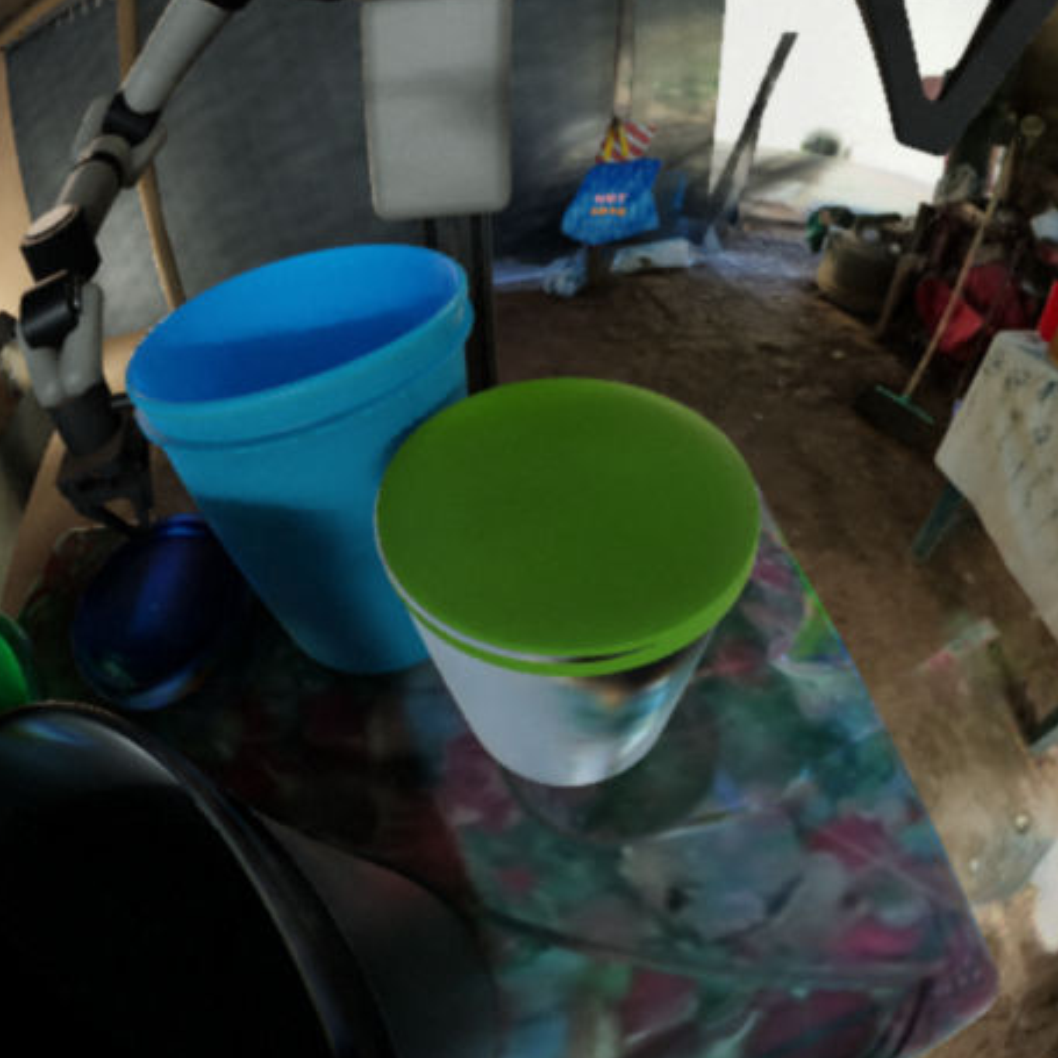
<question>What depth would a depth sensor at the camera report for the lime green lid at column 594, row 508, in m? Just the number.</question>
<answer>0.169</answer>
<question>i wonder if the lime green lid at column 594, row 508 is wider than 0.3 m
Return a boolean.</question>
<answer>False</answer>
